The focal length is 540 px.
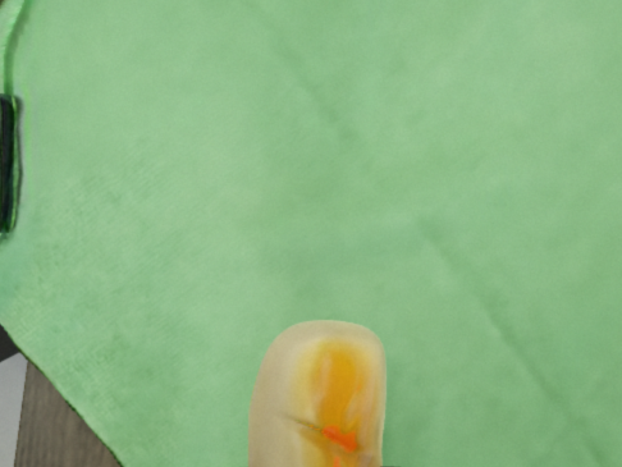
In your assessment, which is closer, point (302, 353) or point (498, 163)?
point (302, 353)

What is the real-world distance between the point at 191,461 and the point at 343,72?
16.0 cm

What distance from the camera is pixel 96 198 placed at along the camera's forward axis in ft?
0.664

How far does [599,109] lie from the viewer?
0.203 meters

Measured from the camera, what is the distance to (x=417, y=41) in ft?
0.658

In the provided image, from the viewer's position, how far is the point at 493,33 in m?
0.200

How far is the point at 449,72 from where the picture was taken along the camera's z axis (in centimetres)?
20.1

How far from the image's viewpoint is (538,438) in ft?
0.688

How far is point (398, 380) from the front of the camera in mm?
208

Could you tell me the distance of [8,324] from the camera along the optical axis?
0.205 m

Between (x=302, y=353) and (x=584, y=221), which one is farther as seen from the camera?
(x=584, y=221)

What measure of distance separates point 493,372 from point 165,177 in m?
0.147

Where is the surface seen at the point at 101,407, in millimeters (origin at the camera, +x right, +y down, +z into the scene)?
(-81, 67, 207)

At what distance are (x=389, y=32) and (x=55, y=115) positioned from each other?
0.127 meters

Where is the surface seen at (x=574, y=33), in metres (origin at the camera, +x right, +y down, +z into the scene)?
(0.098, -0.074, 0.201)

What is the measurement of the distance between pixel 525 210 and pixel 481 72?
0.055 metres
